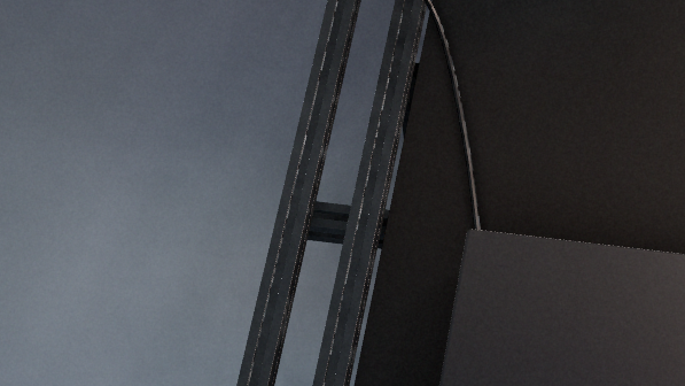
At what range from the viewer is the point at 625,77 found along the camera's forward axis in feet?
6.806

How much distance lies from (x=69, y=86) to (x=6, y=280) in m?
0.341

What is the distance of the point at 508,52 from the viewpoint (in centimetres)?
210.4

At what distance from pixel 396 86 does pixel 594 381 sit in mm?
413

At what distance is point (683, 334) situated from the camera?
72.22 inches

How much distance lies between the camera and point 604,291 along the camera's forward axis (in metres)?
1.865

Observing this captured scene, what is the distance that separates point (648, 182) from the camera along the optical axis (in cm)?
200.5

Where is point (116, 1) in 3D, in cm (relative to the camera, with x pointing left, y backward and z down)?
(35.2, -310.5, -29.8)

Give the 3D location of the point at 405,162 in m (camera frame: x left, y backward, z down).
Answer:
(-0.065, -2.042, -0.031)

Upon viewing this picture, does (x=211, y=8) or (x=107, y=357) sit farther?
(x=211, y=8)

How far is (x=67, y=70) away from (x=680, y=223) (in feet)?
4.346

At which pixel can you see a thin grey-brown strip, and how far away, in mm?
[468, 170], 2022 mm

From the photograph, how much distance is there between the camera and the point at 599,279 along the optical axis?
6.142 ft

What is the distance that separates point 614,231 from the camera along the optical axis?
1.978 metres

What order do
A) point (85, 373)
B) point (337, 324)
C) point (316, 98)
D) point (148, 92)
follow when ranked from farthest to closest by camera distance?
point (148, 92), point (85, 373), point (316, 98), point (337, 324)

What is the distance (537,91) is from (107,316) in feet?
3.118

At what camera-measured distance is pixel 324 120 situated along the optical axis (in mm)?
2049
